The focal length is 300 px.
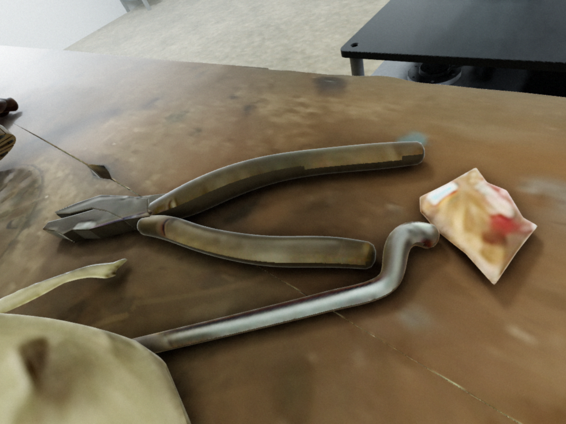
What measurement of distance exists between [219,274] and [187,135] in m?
0.13

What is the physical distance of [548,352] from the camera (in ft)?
0.28

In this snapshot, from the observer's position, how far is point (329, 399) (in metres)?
0.10

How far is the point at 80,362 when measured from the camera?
0.08m

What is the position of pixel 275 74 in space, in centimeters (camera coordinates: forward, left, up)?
(25.4, 0.6, 11.6)

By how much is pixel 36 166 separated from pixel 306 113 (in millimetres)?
244

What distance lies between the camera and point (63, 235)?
17.9 centimetres

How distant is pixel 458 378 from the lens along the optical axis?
0.09 meters

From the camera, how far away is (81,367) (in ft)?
0.26

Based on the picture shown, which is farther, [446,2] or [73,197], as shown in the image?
[446,2]

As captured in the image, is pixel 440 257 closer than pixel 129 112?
Yes

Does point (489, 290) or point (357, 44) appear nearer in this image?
point (489, 290)

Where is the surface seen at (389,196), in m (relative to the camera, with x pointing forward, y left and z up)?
(0.140, -0.051, 0.008)

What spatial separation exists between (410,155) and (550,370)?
0.09 metres

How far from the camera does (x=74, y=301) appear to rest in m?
0.16

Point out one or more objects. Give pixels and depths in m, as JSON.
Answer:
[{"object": "candy wrapper", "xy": [467, 202], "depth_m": 0.119}, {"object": "olive brown handled pliers", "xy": [261, 174], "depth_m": 0.158}, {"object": "thin silver bent rod", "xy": [399, 242], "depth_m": 0.109}]

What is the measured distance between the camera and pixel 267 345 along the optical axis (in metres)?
0.12

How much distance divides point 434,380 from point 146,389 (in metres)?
0.09
